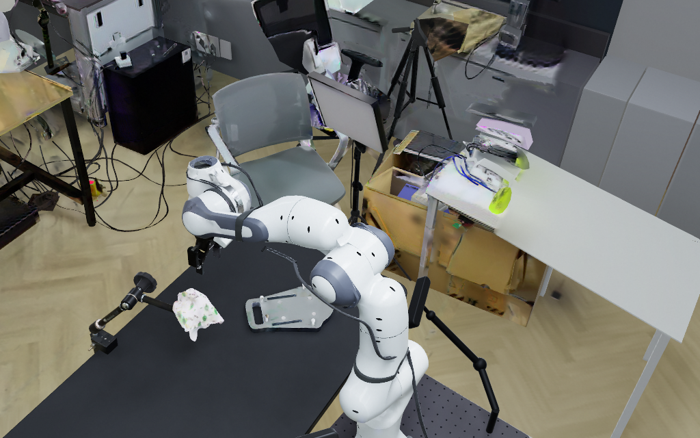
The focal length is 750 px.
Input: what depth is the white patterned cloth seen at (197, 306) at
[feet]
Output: around 6.8 feet
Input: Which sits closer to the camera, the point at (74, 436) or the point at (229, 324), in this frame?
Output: the point at (74, 436)
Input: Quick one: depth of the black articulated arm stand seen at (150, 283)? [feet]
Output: around 7.2 feet
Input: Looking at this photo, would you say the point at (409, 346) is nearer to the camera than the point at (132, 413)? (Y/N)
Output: Y
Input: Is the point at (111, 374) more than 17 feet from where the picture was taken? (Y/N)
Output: N
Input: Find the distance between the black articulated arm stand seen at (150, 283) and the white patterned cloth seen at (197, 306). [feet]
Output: around 0.7 feet
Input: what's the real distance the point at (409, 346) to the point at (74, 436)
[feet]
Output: around 3.2 feet
